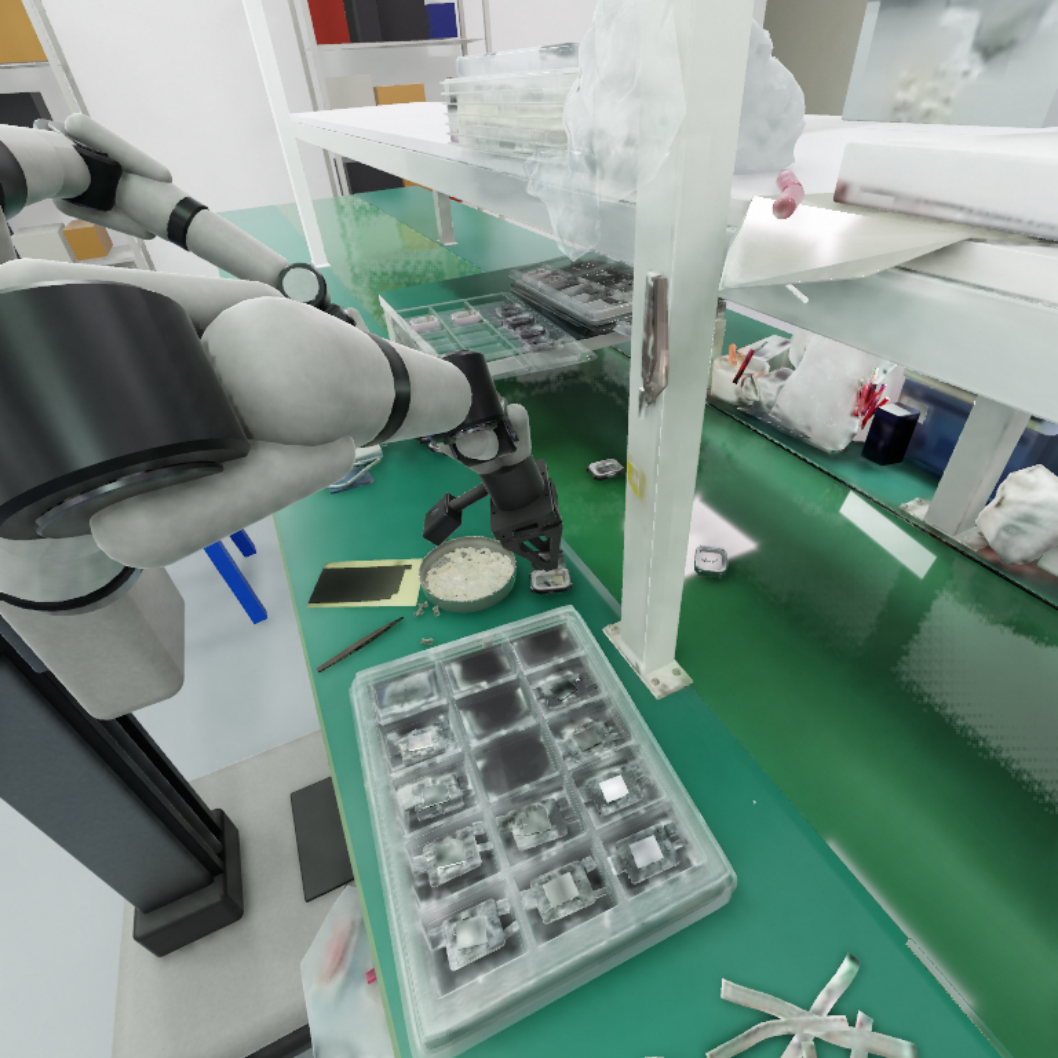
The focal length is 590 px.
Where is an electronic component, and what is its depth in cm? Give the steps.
Location: (458, 852)
Edges: (413, 874), (476, 844)
Size in the image = √((476 − 413)² + (874 − 844)²) = 70 px
Real size ≈ 4.8 cm
Depth = focal length × real size / size in the image = 590 × 4.8 / 70 = 40.5 cm
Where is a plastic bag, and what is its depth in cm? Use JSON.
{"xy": [635, 68], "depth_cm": 30.1}
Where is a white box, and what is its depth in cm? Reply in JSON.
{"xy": [1004, 197], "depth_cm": 22.9}
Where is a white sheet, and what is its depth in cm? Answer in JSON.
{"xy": [838, 248], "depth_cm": 25.8}
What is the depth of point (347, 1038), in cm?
59.6
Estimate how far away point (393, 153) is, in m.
0.906
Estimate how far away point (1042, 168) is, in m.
0.216
